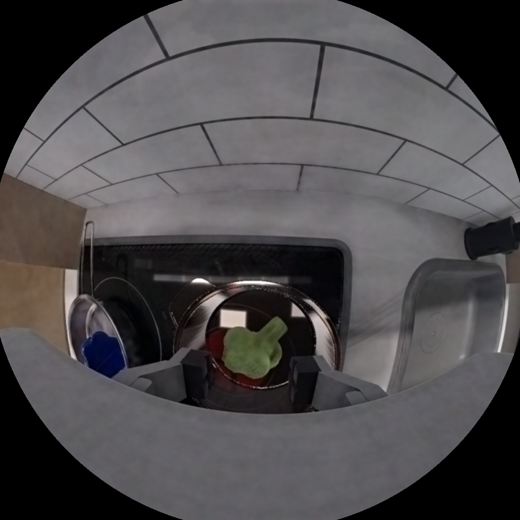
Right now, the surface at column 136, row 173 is six inches from the gripper tips.
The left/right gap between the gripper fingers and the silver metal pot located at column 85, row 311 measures seven inches left.
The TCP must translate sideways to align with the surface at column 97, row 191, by six inches left.
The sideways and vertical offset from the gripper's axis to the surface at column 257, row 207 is zero inches right and four inches up.
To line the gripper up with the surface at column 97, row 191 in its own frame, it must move five inches up.
